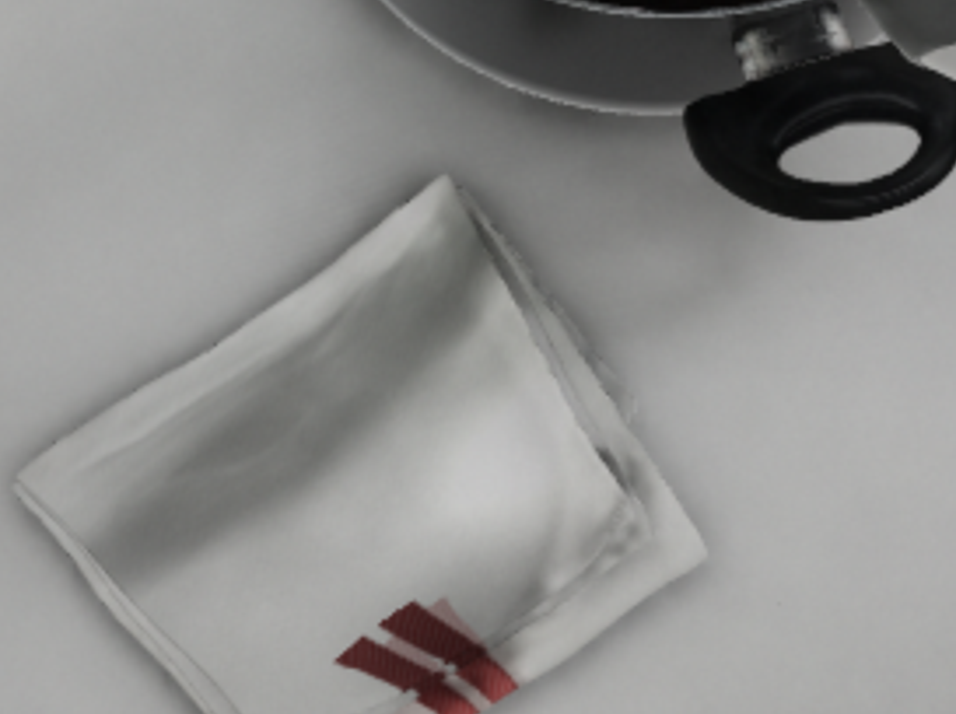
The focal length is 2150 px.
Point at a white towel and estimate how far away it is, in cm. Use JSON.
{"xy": [383, 512], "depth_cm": 65.4}
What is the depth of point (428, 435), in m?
0.665
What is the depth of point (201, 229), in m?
0.700
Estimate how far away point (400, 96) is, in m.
0.725
